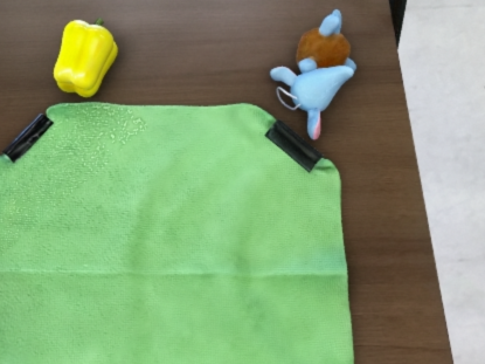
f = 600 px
- Can you tell whether the yellow bell pepper is broader than 2 cm? Format: JSON
- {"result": true}
- Can u tell how long the yellow bell pepper is
[centimetres] Format: JSON
- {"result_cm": 6.9}
- How far does the yellow bell pepper lie from the point of view of this shot? [centimetres] Format: JSON
- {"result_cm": 49.8}
- From this vantage point, how far off is the green cloth at pixel (136, 358)? [centimetres] Format: JSON
- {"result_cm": 44.5}
